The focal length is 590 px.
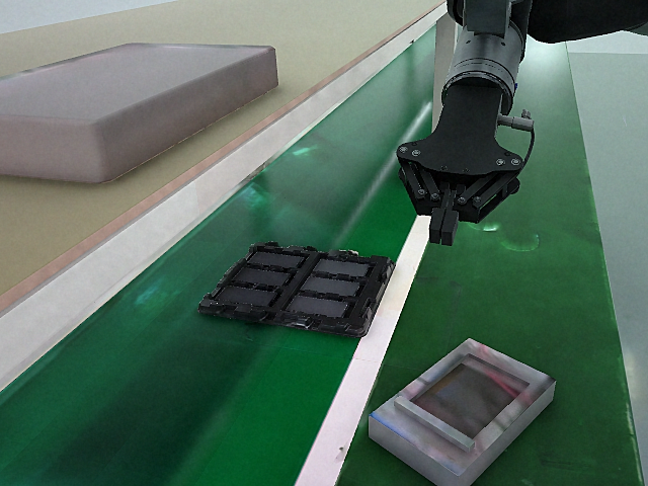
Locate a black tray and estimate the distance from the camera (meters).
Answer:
(373, 296), 0.890 meters

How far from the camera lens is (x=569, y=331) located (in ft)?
2.652

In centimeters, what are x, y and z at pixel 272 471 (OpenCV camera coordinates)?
(-5.4, 24.2, 62.3)

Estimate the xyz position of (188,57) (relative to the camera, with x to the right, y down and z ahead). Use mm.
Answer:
(-87, -120, 383)

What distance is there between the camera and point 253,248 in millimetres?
1044

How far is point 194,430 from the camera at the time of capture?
0.681 metres

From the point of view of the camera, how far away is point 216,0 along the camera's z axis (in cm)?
106.1

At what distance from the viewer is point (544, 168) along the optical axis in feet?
4.487

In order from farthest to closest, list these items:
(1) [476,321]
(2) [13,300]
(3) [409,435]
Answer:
1. (1) [476,321]
2. (3) [409,435]
3. (2) [13,300]

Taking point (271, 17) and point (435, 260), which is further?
point (435, 260)

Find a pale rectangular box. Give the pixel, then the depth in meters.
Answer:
[1, 124], 0.266 meters

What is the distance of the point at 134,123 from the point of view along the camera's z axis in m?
0.277

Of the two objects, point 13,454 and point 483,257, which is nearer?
point 13,454

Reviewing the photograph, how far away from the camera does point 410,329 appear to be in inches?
32.74

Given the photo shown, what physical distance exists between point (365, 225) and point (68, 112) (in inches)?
35.26

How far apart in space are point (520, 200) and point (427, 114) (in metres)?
0.690

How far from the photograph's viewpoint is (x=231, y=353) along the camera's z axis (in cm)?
80.4

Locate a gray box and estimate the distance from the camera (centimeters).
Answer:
[467,420], 63.4 centimeters

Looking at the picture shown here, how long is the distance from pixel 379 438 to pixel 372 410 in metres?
0.053

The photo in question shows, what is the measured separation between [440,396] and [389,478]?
0.377 feet
